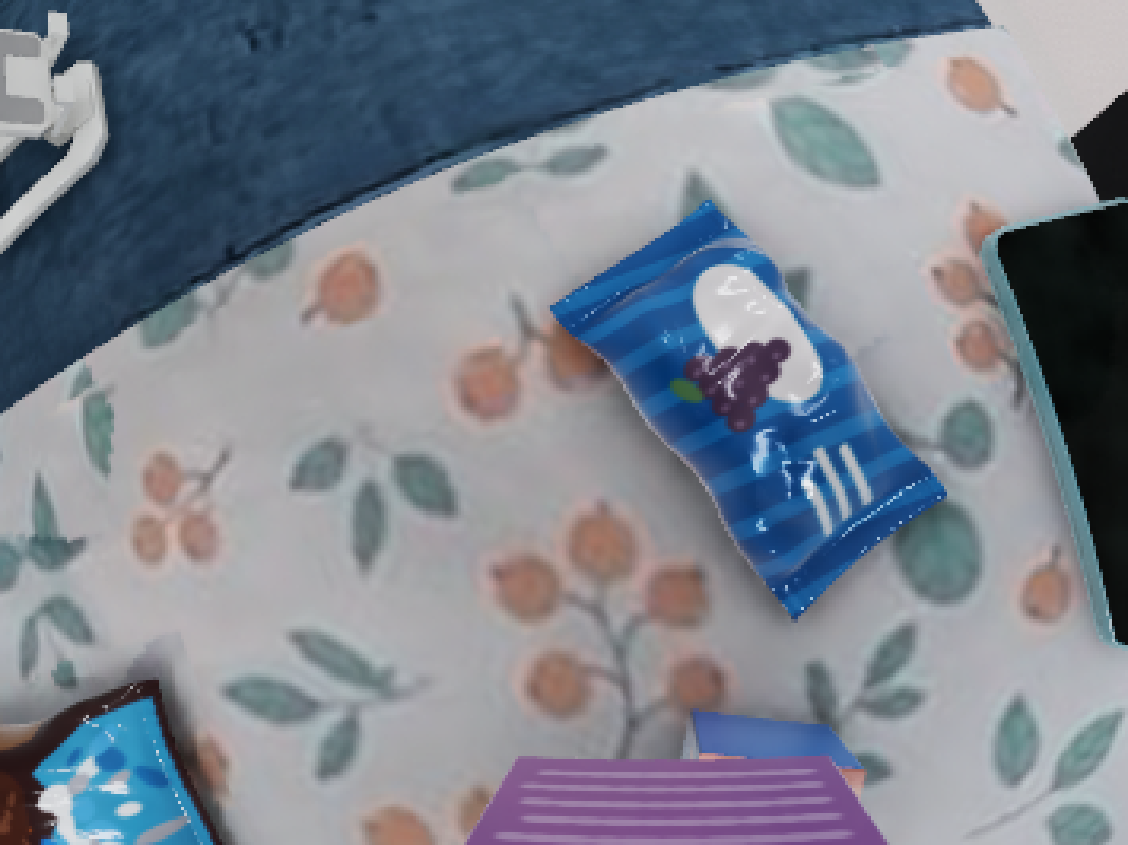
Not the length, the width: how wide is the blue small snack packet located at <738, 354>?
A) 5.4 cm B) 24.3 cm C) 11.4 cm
A
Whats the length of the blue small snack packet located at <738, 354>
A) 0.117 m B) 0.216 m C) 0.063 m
A
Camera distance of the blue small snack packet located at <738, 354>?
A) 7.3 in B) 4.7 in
A
